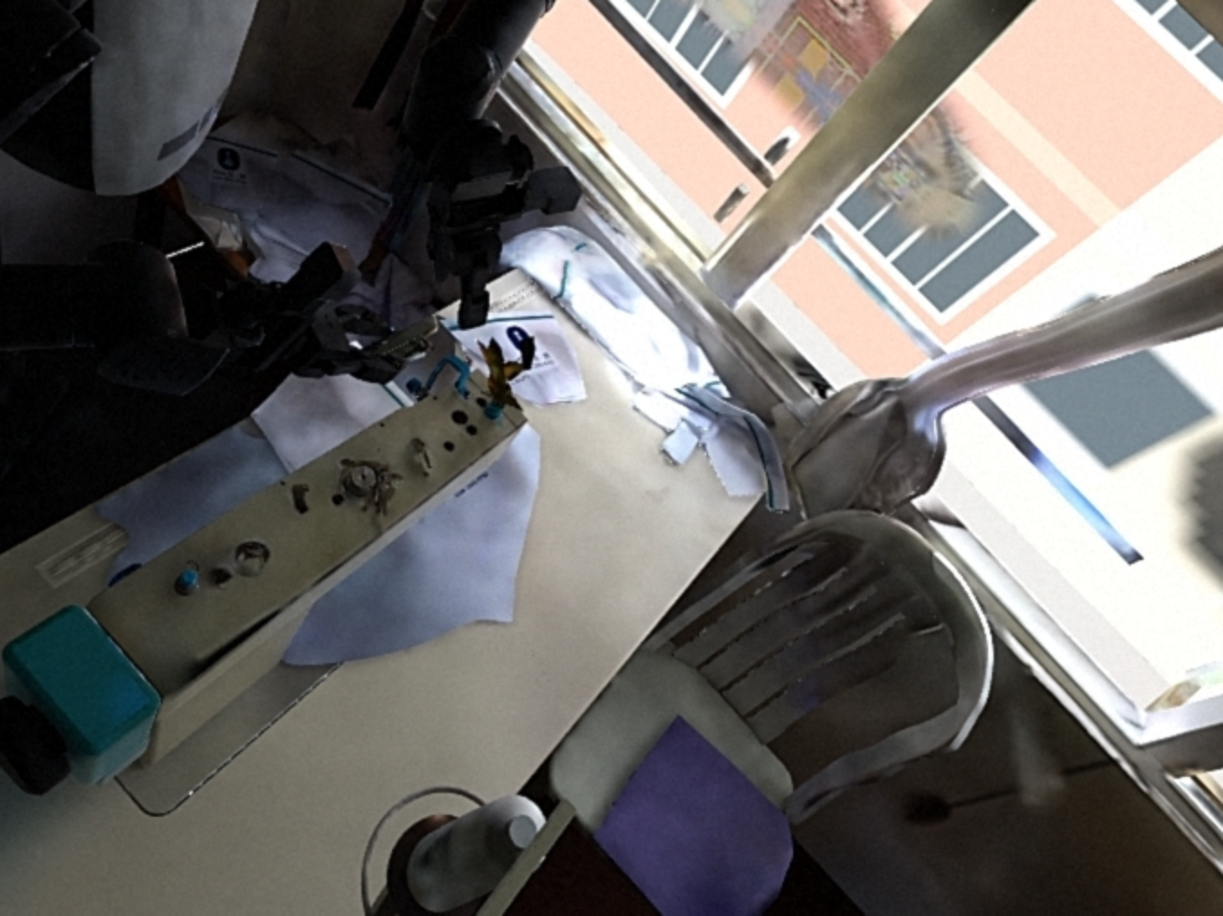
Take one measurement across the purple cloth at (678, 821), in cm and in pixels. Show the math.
Physical span ~ 29.8 cm
Edges: (630, 777), (769, 904)
Span in the image = sqrt((769 - 630)**2 + (904 - 777)**2) = 188 px
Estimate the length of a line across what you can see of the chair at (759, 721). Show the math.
Physical span ~ 44.4 cm
Edges: (688, 594), (812, 814)
Span in the image = sqrt((812 - 688)**2 + (814 - 594)**2) = 253 px
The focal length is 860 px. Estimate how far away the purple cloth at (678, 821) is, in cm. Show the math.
Depth = focal length * physical span / span in the image = 860 * 29.8 / 188 = 136.3 cm
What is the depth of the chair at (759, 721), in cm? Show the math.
Depth = focal length * physical span / span in the image = 860 * 44.4 / 253 = 150.9 cm
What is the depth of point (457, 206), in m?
0.929
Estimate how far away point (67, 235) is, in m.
1.698
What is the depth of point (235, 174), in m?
1.590
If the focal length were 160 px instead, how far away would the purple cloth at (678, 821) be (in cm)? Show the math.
Depth = focal length * physical span / span in the image = 160 * 29.8 / 188 = 25.4 cm
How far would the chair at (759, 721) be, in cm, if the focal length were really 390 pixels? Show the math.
Depth = focal length * physical span / span in the image = 390 * 44.4 / 253 = 68.4 cm
